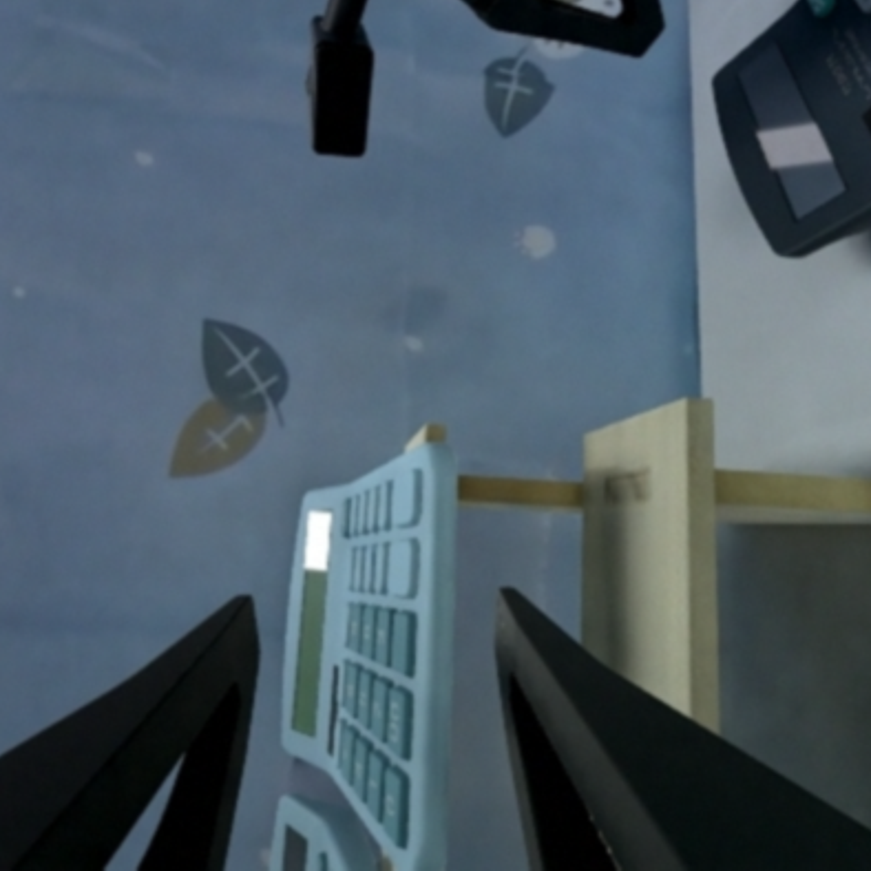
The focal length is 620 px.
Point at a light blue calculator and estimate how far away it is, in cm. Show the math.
Pixel: (376, 730)
Endpoints: (363, 822), (374, 471)
Apparent size = sqrt((374 - 363)**2 + (822 - 471)**2) = 351 px
Real size ~ 11.9 cm
Distance from the camera = focal length * real size / apparent size = 620 * 11.9 / 351 = 21.0 cm
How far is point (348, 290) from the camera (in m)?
0.36
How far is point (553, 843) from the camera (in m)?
0.09
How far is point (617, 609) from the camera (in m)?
0.20
